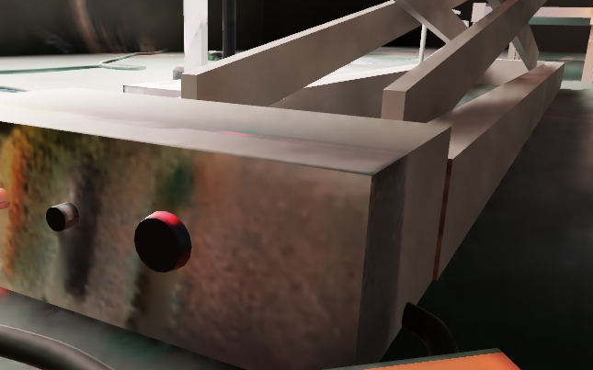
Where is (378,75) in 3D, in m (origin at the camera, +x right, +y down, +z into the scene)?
(0.186, -0.251, 1.353)

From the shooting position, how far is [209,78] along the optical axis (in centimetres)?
68.0

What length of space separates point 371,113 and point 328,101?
0.897 feet

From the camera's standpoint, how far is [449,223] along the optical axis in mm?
501

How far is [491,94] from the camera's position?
100.8 centimetres

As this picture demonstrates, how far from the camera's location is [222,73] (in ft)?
2.313

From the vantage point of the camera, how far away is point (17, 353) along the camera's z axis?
0.337m

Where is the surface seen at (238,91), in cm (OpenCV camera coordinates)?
(-7.5, -12.0, 74.4)

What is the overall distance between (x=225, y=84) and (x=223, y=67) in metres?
0.022

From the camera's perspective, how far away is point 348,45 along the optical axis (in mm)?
1072

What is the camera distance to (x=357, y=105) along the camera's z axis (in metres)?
1.254

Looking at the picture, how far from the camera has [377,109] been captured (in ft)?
4.553

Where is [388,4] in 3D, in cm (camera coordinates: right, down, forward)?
(19.3, -38.3, 125.6)

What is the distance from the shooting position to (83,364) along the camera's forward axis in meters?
0.318
